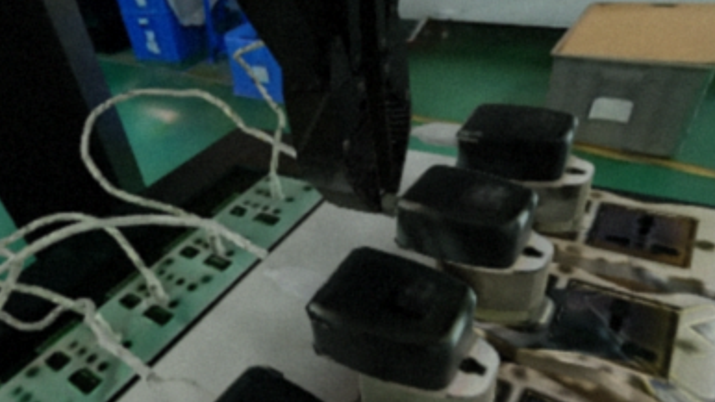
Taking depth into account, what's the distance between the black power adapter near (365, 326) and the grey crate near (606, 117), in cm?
179.4 cm.

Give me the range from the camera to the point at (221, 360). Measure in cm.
21.8 cm.

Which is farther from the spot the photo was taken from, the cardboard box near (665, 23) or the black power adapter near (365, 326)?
The cardboard box.

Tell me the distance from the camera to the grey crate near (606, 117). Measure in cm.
176.3 cm.

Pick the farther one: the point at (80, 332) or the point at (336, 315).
The point at (80, 332).

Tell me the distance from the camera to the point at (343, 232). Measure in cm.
29.7 cm.

